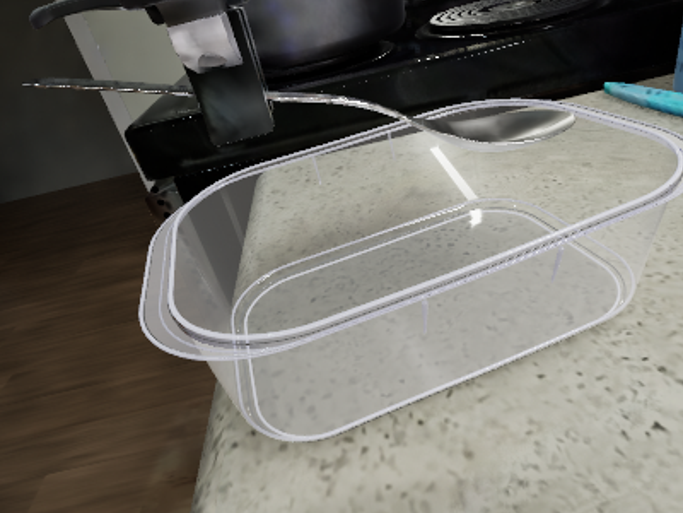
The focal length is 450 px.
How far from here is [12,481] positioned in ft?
4.192

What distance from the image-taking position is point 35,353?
1.742m

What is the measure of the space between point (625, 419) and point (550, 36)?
0.316 metres

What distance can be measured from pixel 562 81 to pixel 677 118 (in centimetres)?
9.6

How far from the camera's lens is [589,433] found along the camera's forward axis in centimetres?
13.9

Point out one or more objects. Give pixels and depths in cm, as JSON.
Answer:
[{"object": "clear plastic container", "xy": [333, 253], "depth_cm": 24.6}, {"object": "metal spoon", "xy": [465, 134], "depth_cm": 18.3}]

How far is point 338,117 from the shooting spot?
1.209 feet

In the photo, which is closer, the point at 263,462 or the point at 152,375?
the point at 263,462

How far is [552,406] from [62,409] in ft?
5.470

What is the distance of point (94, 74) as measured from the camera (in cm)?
177.2

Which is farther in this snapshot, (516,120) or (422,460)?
(516,120)

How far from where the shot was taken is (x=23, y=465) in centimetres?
131.3

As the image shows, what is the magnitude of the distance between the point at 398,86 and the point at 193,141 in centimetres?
17.3

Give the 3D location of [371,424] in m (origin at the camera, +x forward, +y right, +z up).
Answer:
(0.159, 0.011, -0.058)

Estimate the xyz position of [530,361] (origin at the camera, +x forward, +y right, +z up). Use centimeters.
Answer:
(16.5, 6.9, -3.8)

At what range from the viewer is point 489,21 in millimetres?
430

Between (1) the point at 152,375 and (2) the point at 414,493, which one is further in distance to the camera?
(1) the point at 152,375

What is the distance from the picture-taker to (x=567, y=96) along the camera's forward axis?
375 millimetres
